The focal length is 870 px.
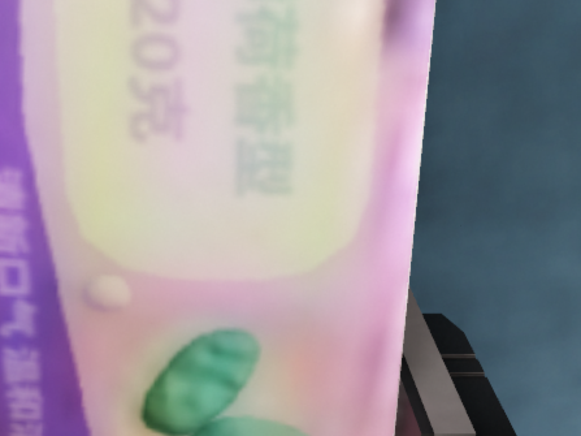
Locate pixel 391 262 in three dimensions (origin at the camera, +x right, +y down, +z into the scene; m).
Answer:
(0.012, 0.005, 0.108)

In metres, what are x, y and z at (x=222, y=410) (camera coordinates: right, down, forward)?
(-0.009, 0.025, 0.116)

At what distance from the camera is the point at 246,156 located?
0.327ft

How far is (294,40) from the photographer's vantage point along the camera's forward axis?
0.094m

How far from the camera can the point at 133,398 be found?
11.4 cm

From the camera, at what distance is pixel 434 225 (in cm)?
16.9

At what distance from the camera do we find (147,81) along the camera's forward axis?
94 mm

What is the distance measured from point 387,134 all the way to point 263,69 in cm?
1.6

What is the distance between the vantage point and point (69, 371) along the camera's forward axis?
111mm

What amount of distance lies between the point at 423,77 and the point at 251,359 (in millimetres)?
42

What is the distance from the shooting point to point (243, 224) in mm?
104

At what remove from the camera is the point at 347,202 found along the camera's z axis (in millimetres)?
104

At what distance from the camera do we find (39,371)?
0.110m

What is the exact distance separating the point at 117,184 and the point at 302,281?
2.6cm

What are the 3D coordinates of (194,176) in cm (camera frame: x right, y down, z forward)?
(-1.1, -0.5, 10.0)
